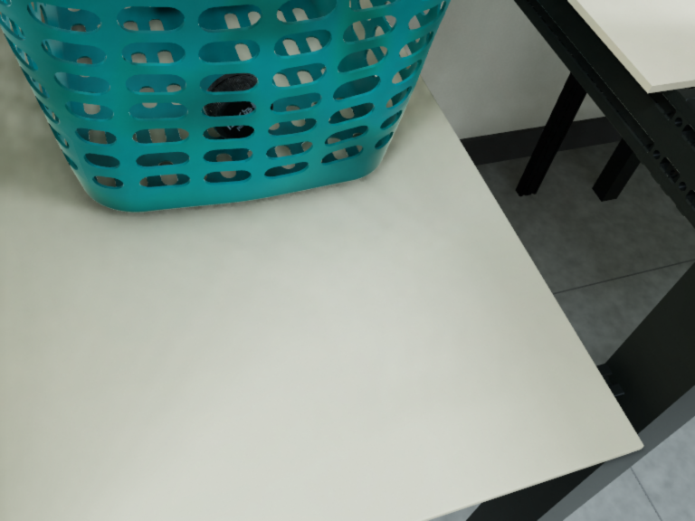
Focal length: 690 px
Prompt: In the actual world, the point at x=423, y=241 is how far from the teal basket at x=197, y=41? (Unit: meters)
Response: About 0.183 m, straight-line.

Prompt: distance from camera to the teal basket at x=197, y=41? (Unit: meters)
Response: The teal basket at x=197, y=41 sits about 0.293 m away.

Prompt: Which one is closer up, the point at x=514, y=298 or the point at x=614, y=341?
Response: It's the point at x=514, y=298.

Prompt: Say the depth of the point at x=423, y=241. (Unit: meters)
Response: Roughly 0.414 m.

